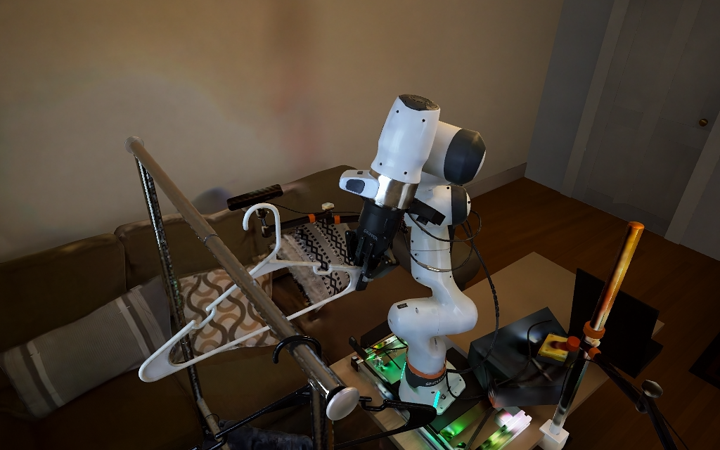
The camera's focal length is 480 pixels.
<question>How distant is the grey striped pillow located at (92, 352) from the emergency stop box located at (553, 354)?</question>
<answer>Around 1.69 metres, point to point.</answer>
<question>how far is it the white clothes hanger located at (161, 360) to the clothes rack located at (232, 265)</question>
<answer>About 0.18 metres.</answer>
<question>What is the distance between the camera and the clothes rack located at (232, 265)?</question>
<answer>I'd say 0.64 metres.</answer>
<question>For this image, determine the depth of the black clothes hanger located at (425, 417).</question>
<answer>The depth is 0.69 metres.</answer>
<question>Tell me how far into the scene the white clothes hanger located at (161, 360) sits, measured from the camera.</question>
<answer>Close to 0.68 metres.</answer>
<question>Which is farther away in this picture, point (564, 288) or the emergency stop box located at (553, 354)?</question>
<answer>Point (564, 288), I'd say.</answer>
<question>distance from camera to the grey striped pillow located at (92, 352)?</question>
<answer>I'd say 1.86 metres.</answer>
